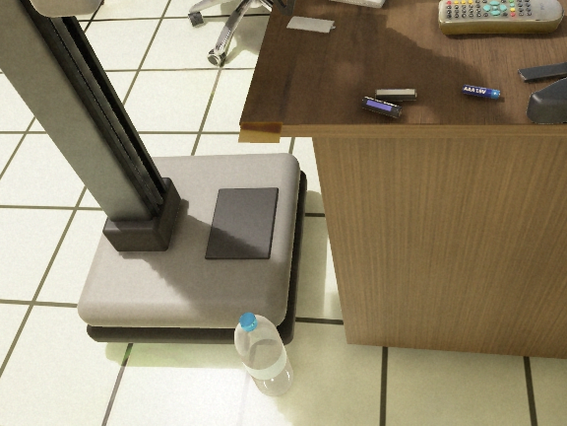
Is the office chair seen at (219, 53) or the white flat rectangular block seen at (321, 26) the nearer one?
Answer: white flat rectangular block
Need to know the nearer one: pixel (442, 156) or the clear water bottle seen at (270, 359).
Answer: pixel (442, 156)
distance from the blue battery seen at (477, 92) to the clear water bottle seen at (270, 359) (metres)?
Answer: 0.64
Going by depth from the camera, is pixel (384, 351) the nearer one relative to the blue battery seen at (477, 92)? (Y/N)
Answer: N
If I'm looking through this camera, how far away is the dark battery seen at (374, 106) (metres)?
Answer: 0.66
is the camera less than 2 m away from pixel (161, 199)
(Y/N)
Answer: Y
Judging by depth only, is pixel (130, 206) nearer to the viewer than pixel (64, 232)? (Y/N)
Answer: Y
What's the 3D distance pixel (161, 199) to the dark battery seen at (374, 106) (metres)?
Answer: 0.70
